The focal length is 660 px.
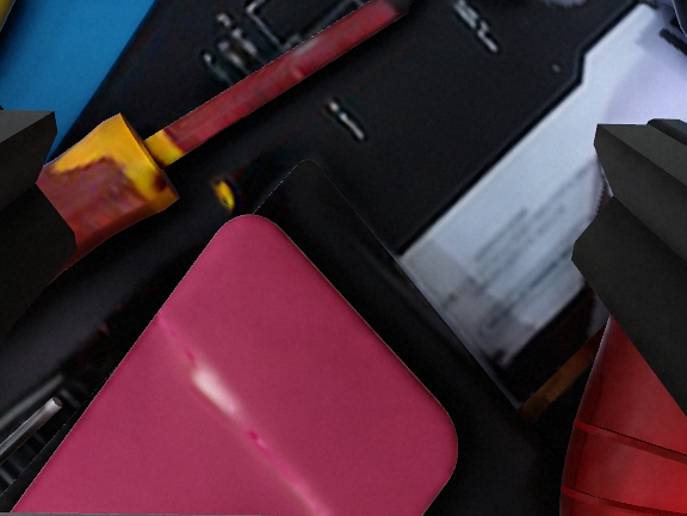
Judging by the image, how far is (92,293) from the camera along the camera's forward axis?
16.9 centimetres

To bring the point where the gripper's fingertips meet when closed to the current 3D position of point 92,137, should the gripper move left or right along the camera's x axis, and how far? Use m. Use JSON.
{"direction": "left", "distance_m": 0.055}

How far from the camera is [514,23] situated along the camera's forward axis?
0.559 ft

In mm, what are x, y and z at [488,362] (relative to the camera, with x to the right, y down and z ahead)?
(38, 27, 170)

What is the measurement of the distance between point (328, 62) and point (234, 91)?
2.5 centimetres

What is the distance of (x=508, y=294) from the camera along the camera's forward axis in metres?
0.170

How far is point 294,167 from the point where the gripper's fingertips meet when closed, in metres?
0.055

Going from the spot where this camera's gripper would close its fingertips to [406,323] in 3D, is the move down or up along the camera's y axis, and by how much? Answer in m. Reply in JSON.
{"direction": "down", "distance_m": 0.033}

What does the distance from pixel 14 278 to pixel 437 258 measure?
109 mm

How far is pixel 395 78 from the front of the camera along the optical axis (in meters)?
0.170

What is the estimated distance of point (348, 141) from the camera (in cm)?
17.0

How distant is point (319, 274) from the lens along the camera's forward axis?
0.515 ft

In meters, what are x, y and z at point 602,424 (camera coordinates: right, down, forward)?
(0.054, 0.035, 0.137)

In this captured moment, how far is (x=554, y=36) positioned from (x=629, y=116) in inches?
1.12

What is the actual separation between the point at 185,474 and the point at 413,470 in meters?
0.054

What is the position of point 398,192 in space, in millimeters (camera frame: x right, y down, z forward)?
(14, -17, 170)

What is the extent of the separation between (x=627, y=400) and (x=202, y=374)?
94mm

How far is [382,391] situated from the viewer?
0.156 meters

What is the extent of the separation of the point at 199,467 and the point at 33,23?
11.8 centimetres

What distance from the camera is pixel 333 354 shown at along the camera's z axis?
156 millimetres

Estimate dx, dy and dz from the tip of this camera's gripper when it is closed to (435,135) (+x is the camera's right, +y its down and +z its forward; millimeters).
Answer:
(26, -16, 60)

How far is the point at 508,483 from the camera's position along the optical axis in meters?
0.168
